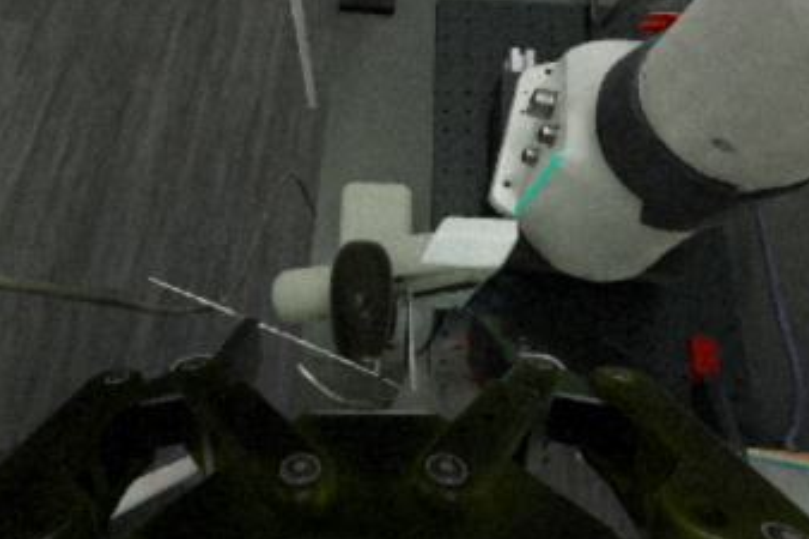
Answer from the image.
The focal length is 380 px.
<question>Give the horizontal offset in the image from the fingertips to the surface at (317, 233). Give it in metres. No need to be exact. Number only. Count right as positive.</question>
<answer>-0.05</answer>
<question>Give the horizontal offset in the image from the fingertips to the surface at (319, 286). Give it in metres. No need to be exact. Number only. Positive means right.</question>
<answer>-0.03</answer>
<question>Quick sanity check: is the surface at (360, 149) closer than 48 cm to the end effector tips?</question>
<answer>Yes.</answer>
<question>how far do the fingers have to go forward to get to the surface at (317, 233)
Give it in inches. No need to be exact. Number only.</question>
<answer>10</answer>
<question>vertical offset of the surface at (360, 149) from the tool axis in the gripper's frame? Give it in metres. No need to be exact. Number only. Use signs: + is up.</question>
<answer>0.09</answer>
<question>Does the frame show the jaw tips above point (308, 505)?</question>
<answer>Yes.</answer>
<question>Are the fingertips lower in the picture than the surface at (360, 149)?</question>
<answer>Yes.</answer>
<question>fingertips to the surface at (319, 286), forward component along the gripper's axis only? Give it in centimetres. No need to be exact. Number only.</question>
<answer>7</answer>
